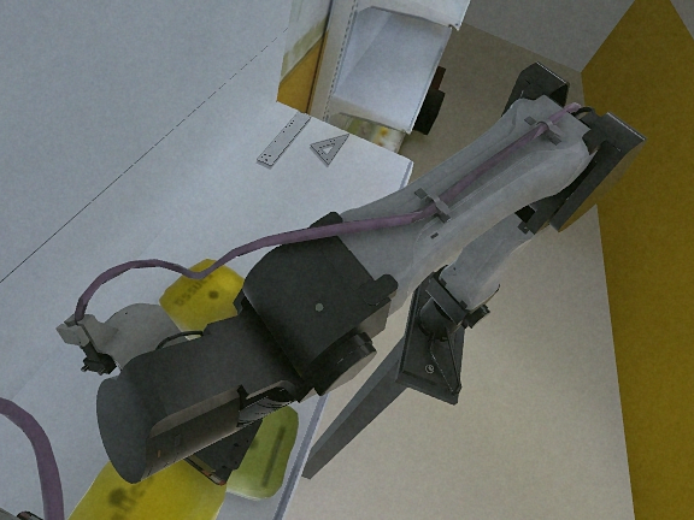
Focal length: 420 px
- Report the depth value at the point at (428, 253).
- approximately 248 millimeters
- Report the depth value at the point at (52, 458).
- approximately 167 millimeters
- Report the depth value at the point at (593, 137).
- approximately 275 millimeters
- Report the depth value at the point at (540, 83).
- approximately 295 millimeters
- Report the depth value at the point at (463, 232).
- approximately 264 millimeters
- Report the depth value at the point at (604, 145).
- approximately 279 millimeters
- Range to the point at (404, 231)?
- approximately 250 millimeters
